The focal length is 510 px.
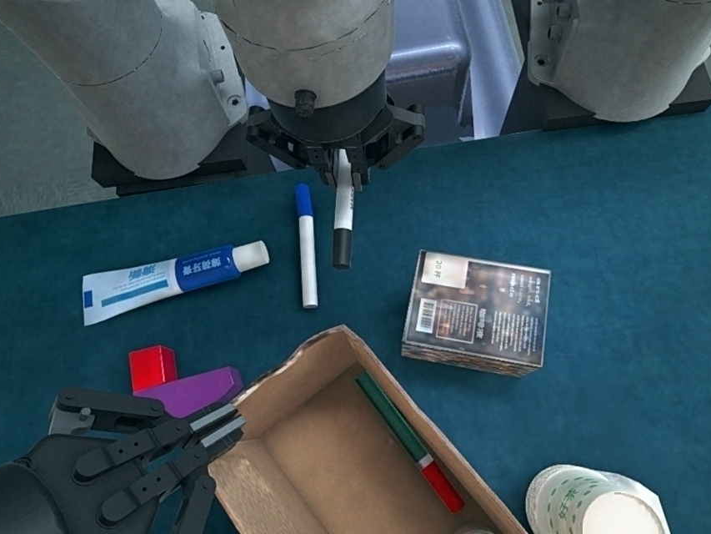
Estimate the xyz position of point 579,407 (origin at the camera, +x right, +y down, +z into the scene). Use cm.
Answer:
(20.6, 12.9, 47.6)

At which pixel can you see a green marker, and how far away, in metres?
(411, 448), 0.460 metres

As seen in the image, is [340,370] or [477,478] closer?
[477,478]

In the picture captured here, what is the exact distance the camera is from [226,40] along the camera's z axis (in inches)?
23.83

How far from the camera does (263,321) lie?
525 mm

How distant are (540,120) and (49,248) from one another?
0.563 m

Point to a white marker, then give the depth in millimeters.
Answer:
(308, 261), 525 millimeters

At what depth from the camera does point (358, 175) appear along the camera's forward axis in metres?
0.416

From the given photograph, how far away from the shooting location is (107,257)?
0.561 meters

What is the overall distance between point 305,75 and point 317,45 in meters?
0.020

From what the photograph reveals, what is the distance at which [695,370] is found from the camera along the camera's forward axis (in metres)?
0.478

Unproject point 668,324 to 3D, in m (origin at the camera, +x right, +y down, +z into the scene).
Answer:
(0.297, 0.055, 0.492)

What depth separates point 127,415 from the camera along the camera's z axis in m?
0.301

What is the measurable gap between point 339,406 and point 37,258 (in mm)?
377

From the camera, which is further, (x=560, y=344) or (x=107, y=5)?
(x=560, y=344)

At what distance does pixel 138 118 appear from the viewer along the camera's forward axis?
0.483 metres

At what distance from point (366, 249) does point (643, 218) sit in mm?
283

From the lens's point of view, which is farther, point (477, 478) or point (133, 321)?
point (133, 321)

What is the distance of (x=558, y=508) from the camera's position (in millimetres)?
384
